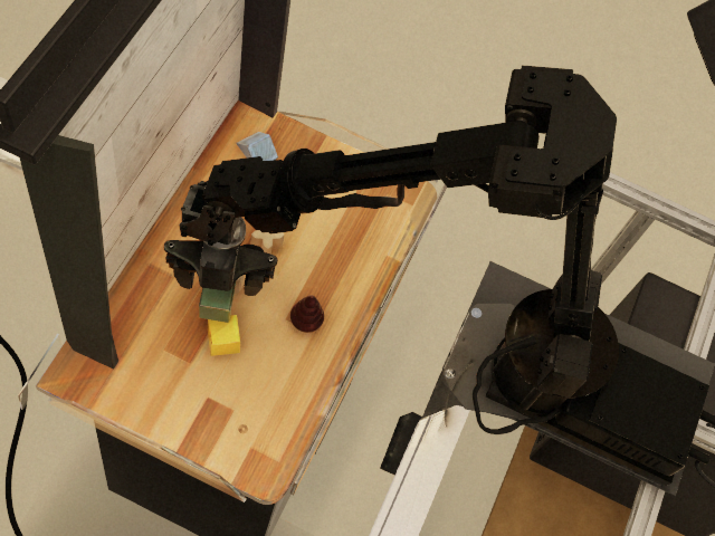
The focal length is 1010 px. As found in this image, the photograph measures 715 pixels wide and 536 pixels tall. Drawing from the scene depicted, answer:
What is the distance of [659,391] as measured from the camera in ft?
3.073

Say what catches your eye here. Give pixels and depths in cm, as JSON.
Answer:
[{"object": "brown toy tree", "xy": [311, 312], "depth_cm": 97.6}, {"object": "yellow block", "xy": [228, 334], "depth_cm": 96.1}]

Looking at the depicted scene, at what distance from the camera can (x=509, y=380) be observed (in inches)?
37.01

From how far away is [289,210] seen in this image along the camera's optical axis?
0.760 meters

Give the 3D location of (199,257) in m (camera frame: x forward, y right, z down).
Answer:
(0.900, -0.142, -0.009)

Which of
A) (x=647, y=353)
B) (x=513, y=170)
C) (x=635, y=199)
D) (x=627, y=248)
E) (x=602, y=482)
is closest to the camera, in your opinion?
(x=513, y=170)

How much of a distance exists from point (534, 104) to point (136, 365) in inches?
19.29

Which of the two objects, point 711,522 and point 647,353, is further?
point 711,522

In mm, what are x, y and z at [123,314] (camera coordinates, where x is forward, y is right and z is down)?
(986, -230, 45)

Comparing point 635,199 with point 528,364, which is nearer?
point 528,364

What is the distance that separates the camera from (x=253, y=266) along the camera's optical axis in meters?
0.904

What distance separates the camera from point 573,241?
73.8 centimetres

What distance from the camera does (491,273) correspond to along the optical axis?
1.037 metres

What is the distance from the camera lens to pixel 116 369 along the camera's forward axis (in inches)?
37.80

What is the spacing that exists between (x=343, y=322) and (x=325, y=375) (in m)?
0.061

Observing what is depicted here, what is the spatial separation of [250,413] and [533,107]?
17.41 inches

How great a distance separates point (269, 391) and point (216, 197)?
0.255m

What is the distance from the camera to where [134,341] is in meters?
0.975
